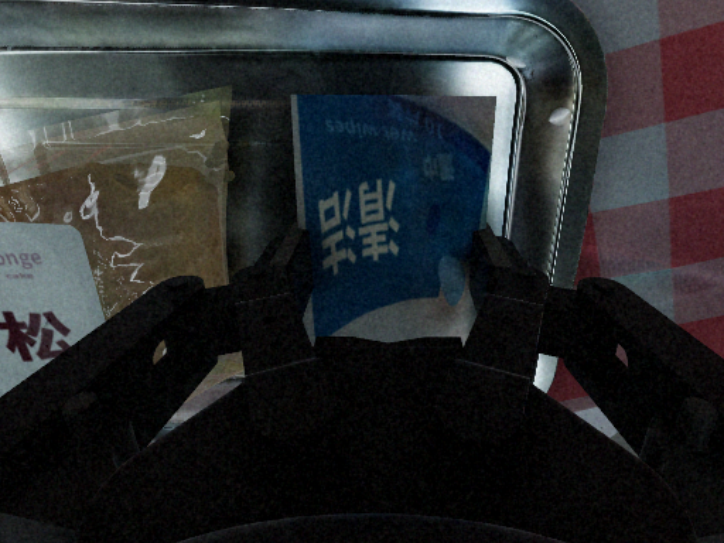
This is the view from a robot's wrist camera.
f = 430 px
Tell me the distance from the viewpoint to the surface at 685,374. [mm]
77 mm

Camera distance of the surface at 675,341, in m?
0.085 m

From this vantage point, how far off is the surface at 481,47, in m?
0.131 m

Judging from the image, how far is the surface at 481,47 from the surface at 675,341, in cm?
10.2 cm

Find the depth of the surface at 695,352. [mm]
81 mm

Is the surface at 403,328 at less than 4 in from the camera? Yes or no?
No

